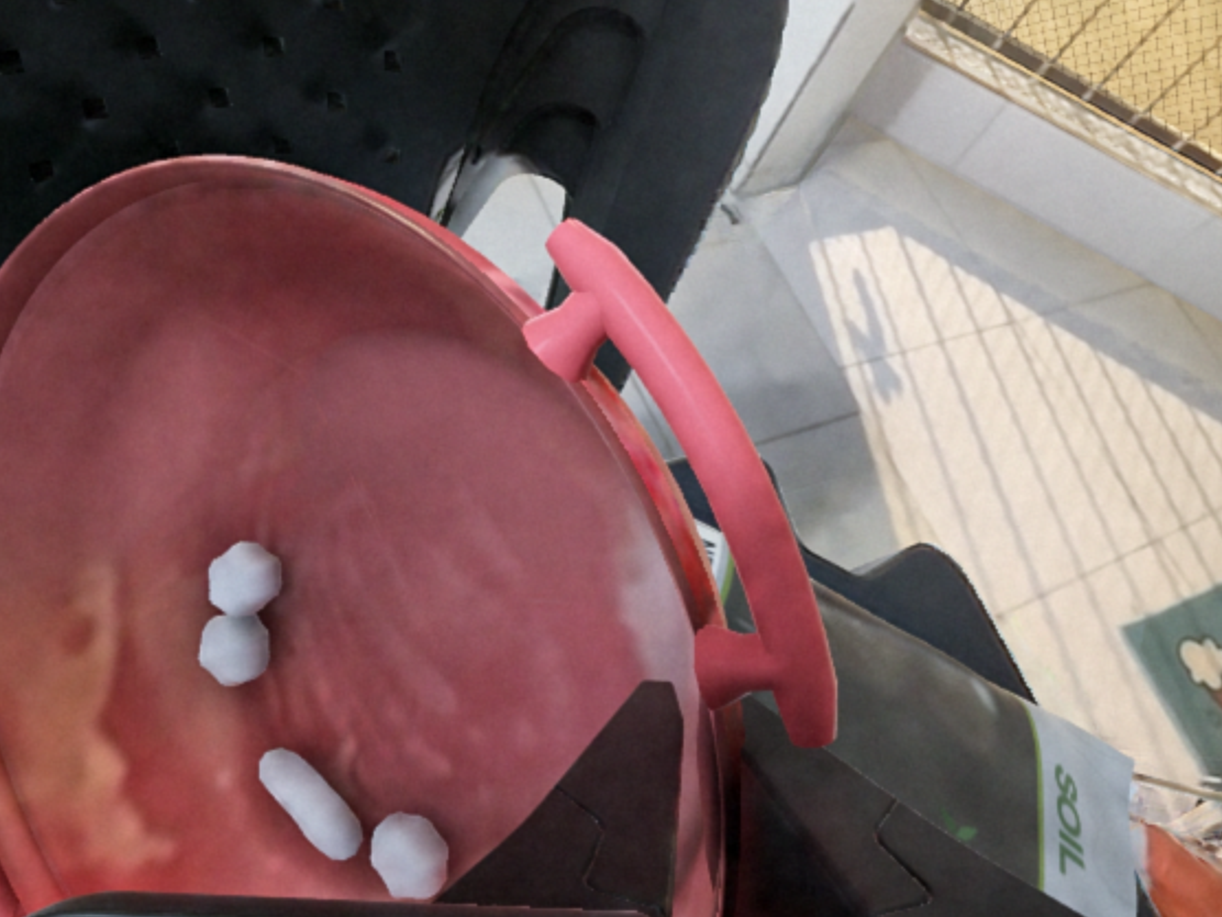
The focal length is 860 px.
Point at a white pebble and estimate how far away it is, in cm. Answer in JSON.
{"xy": [407, 847], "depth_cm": 14.7}
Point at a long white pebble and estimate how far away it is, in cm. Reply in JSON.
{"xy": [297, 779], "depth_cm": 16.0}
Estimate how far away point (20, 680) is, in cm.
15.4
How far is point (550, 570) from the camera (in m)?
0.137
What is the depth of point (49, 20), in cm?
30.1
